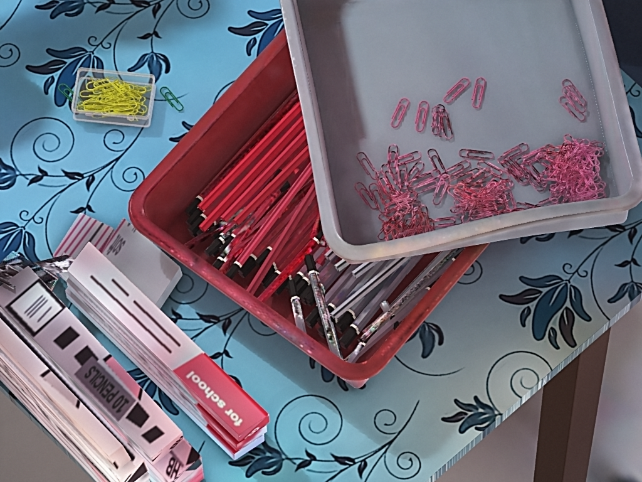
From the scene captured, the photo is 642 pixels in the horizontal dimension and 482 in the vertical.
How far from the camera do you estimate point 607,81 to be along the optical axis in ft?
6.727

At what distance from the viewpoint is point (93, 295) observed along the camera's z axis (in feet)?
6.814

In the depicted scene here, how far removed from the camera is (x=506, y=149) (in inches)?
82.20

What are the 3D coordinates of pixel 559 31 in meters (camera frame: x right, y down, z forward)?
(0.201, -0.176, 2.133)

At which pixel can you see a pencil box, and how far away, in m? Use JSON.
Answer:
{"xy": [180, 363], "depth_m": 2.047}

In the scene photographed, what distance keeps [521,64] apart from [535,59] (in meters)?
0.013

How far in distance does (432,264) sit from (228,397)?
21.7cm

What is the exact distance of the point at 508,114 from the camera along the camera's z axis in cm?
210.1

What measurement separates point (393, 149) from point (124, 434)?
324 millimetres

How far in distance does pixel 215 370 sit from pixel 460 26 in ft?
1.191

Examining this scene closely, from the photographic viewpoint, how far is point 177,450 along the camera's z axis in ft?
6.599

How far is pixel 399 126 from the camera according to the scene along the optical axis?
6.894 feet

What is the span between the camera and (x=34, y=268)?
2.119 metres

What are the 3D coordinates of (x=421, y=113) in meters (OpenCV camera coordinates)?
(0.083, -0.105, 2.106)

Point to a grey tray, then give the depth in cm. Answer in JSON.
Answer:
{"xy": [414, 48], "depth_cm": 213.3}

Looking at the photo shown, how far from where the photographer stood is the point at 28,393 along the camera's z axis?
2.034 meters
